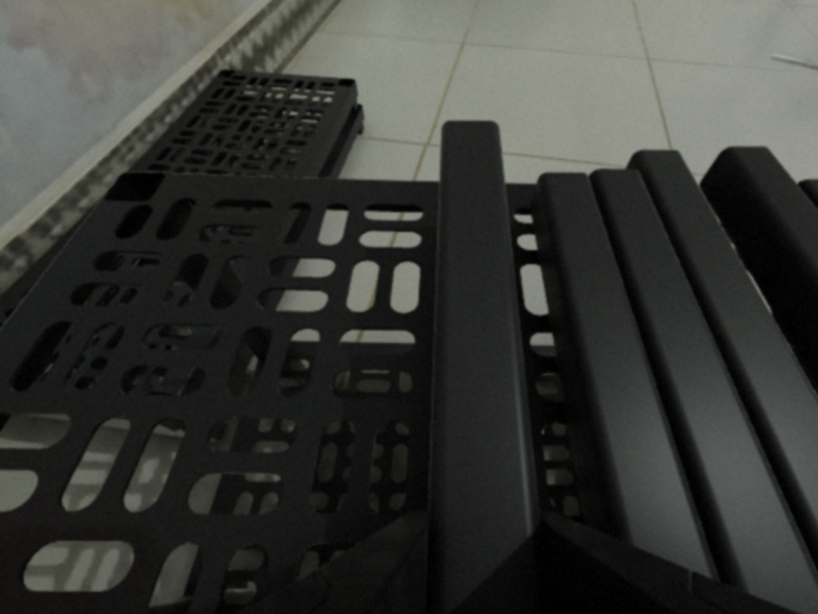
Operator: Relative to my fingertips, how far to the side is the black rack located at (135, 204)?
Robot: 15.8 cm to the left
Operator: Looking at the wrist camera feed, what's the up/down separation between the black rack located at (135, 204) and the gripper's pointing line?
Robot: 11.3 cm up
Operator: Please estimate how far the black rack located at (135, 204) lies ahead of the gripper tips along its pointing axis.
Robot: 9.2 cm
